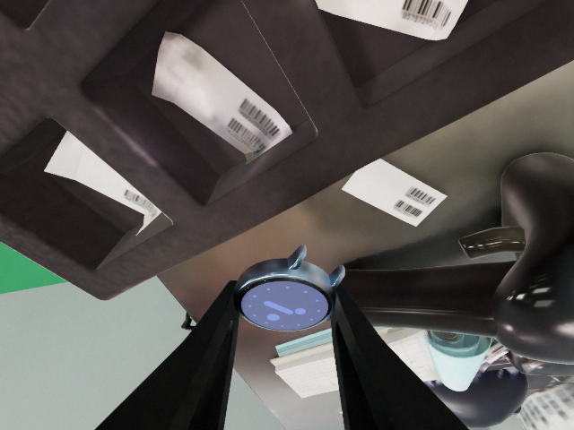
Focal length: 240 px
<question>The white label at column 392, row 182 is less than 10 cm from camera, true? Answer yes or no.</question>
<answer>no</answer>
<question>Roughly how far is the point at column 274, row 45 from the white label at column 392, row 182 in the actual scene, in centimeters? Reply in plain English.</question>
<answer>roughly 10.3 cm</answer>
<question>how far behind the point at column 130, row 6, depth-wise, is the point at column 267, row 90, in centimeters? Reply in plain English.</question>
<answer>Approximately 3.9 cm.</answer>
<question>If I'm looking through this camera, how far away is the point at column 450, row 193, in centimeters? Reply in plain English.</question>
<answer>I'd say 15.4 cm.</answer>
